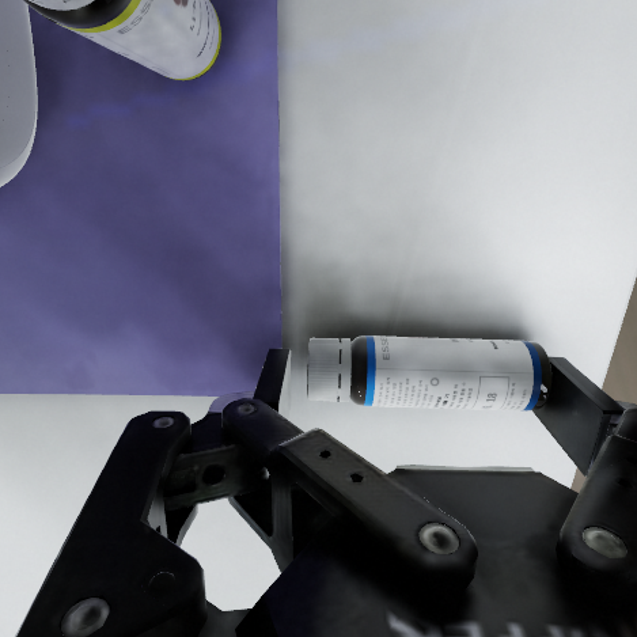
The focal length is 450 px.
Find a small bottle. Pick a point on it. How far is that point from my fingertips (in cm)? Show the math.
Where the fingertips would meet: pixel (409, 363), depth ≈ 17.0 cm
Small bottle: pixel (448, 372), depth ≈ 14.2 cm
Forward = object depth - fingertip depth = 14.2 - 17.0 = -2.8 cm
Right of the fingertips ≈ 0.8 cm
Down from the fingertips ≈ 0.1 cm
Straight-line distance = sqrt(forward^2 + right^2 + down^2) = sqrt((-2.8)^2 + 0.8^2 + 0.1^2) = 2.9 cm
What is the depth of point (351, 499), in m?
0.077
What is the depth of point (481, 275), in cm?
15.5
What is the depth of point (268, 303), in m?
0.156
